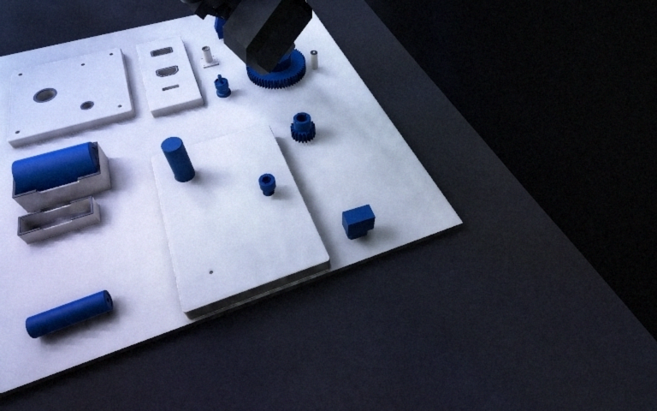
When the blue thin rod at [50, 323] and the blue gear at [305, 125] are compared by distance to the camera, the closer is the blue thin rod.
Looking through the camera, the point at [446, 253] is about 322 millimeters away.
The depth at the point at [102, 40] is 481 millimeters.
Between the blue thick cylinder at [41, 166] and the point at [20, 410], the nearer to the camera turns out to be the point at [20, 410].
The point at [615, 400] has a depth from the camera of 261 millimeters.
From the camera's viewpoint, the farther of the point at [220, 408] and the point at [230, 145] is the point at [230, 145].
The distance of the blue gear at [305, 125] from the blue thick cylinder at [41, 166] is about 213 millimeters.
